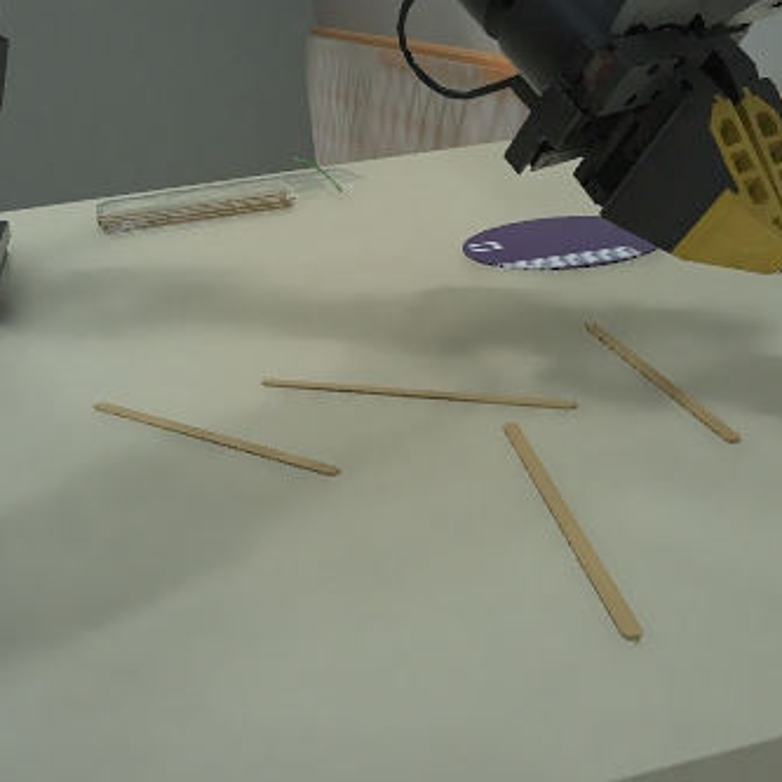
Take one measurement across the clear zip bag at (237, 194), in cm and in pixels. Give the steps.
Real size ≈ 20.8 cm
Opposite edges: (98, 226), (349, 169)
Size in pixels = √((349 - 98)² + (226 - 169)²) = 257 px
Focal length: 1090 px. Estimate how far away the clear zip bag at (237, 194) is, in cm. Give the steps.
Depth = focal length · real size / size in pixels = 1090 · 20.8 / 257 = 88.2 cm
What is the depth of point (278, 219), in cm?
79.5
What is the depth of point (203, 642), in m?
0.296
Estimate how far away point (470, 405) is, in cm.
43.3
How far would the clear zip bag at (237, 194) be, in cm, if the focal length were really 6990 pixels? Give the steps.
Depth = focal length · real size / size in pixels = 6990 · 20.8 / 257 = 565.7 cm
